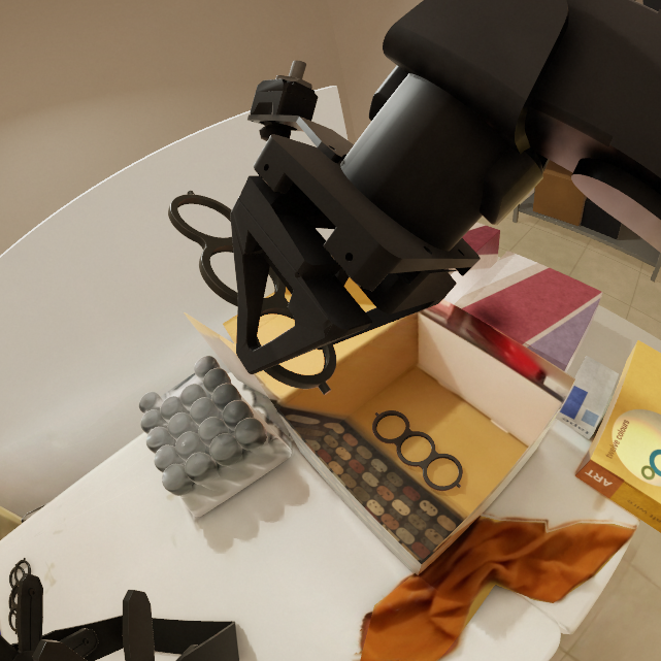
Prompt: Find which of the surface at [642, 182] and the surface at [590, 544] lies farther from the camera.
Response: the surface at [590, 544]

Prompt: Find which of the surface at [372, 224] and the black star-shaped rack at [193, 642] lies farther from the camera.
Response: the black star-shaped rack at [193, 642]

Prompt: Find which of the surface at [274, 311] and the orange cloth at [573, 552] lies farther from the camera.
Response: the orange cloth at [573, 552]

Prompt: Find which of the surface at [595, 367] and the surface at [619, 190] lies farther from the camera.
Response: the surface at [595, 367]

Prompt: what depth is the surface at [457, 191] at
Response: about 0.102 metres

